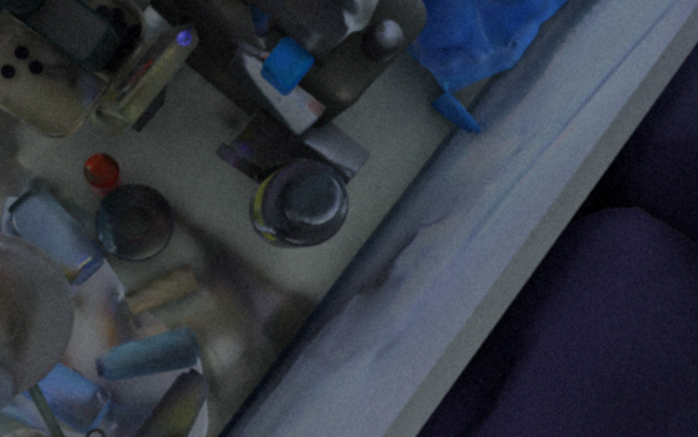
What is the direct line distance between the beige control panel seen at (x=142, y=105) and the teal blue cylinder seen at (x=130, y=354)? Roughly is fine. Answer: My estimate is 12 in.
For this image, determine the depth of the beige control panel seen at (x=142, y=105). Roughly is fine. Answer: Looks like 28 in.
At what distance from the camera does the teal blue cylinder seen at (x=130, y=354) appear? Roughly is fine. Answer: 34 in or so.
